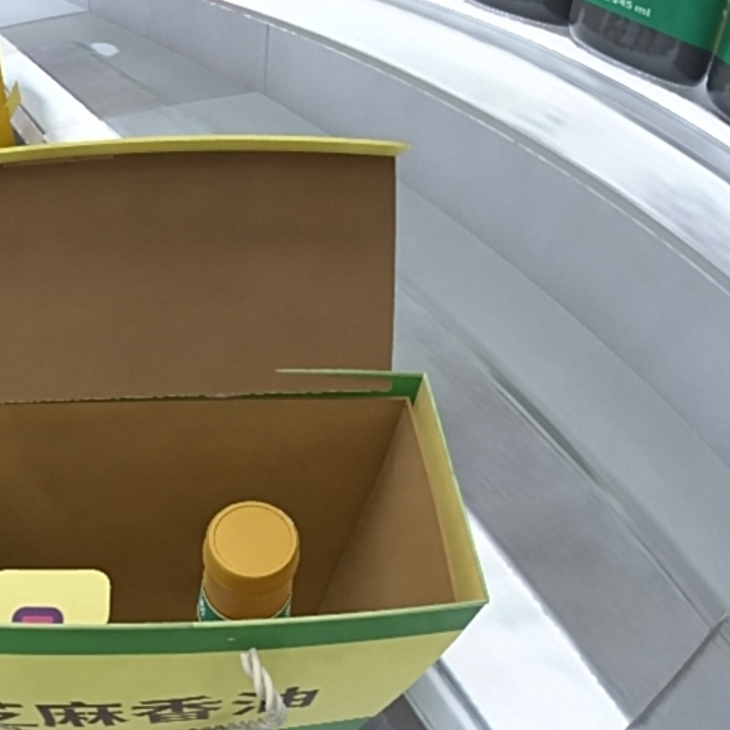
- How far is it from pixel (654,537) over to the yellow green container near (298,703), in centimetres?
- That's roughly 32.1cm.
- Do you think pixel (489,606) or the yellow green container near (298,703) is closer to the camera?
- It's the yellow green container near (298,703).
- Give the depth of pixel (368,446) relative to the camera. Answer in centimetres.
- Depth: 25.0cm.
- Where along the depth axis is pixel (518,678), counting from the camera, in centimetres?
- 32.8cm from the camera.
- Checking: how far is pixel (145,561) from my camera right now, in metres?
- It's about 0.285m away.
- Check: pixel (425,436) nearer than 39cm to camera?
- yes
